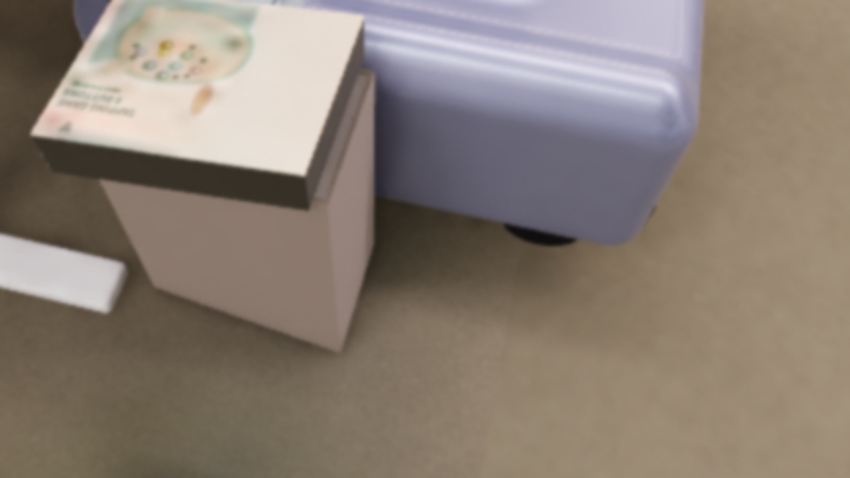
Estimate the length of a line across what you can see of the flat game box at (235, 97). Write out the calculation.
Real size ~ 26.2 cm
Edges: (67, 72), (343, 114)
Size in pixels = sqrt((343 - 67)**2 + (114 - 72)**2) = 279 px
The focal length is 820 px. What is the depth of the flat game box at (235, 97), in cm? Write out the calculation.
Distance from the camera = focal length * real size / size in pixels = 820 * 26.2 / 279 = 77.0 cm
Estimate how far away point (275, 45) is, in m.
0.79
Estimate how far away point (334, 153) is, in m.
0.80
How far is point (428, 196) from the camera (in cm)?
104.7
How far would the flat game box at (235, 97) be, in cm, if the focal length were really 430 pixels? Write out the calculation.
Distance from the camera = focal length * real size / size in pixels = 430 * 26.2 / 279 = 40.4 cm
